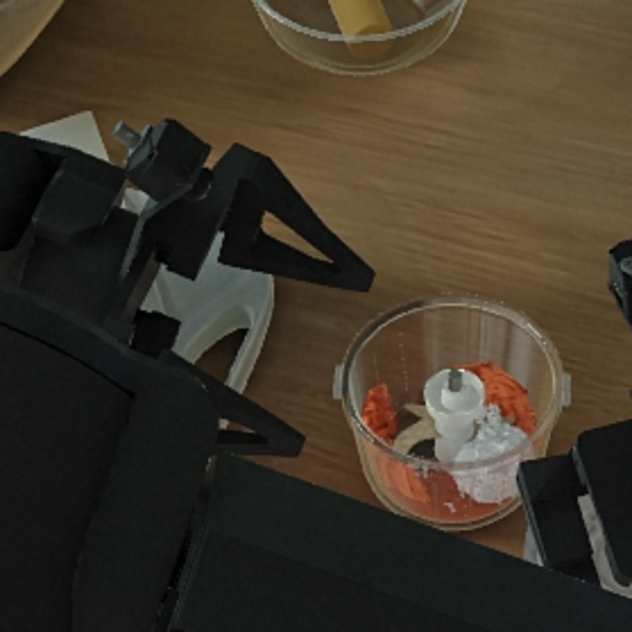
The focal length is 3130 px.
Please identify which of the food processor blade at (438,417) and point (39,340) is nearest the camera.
Point (39,340).
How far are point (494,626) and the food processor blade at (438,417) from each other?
0.55 m.
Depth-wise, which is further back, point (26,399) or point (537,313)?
Point (537,313).
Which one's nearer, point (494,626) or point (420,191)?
Point (494,626).
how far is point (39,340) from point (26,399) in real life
0.02 m.
